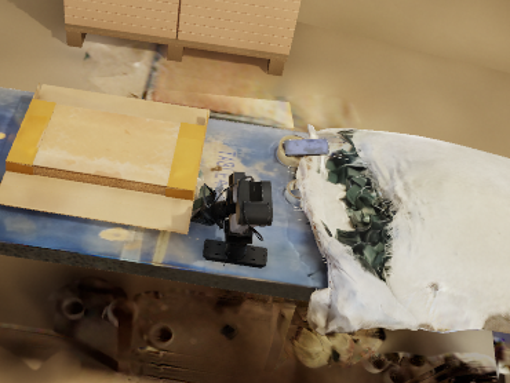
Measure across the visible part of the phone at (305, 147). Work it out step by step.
True size ≈ 15.5 cm
Edges: (284, 148), (329, 146)
Size in pixels = sqrt((329 - 284)^2 + (148 - 146)^2) = 45 px
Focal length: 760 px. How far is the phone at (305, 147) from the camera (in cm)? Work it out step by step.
Distance = focal length * true size / size in pixels = 760 * 15.5 / 45 = 261.8 cm
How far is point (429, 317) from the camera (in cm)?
219.0
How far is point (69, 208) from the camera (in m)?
2.42
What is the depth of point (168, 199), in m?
2.48
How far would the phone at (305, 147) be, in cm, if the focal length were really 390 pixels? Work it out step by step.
Distance = focal length * true size / size in pixels = 390 * 15.5 / 45 = 134.3 cm
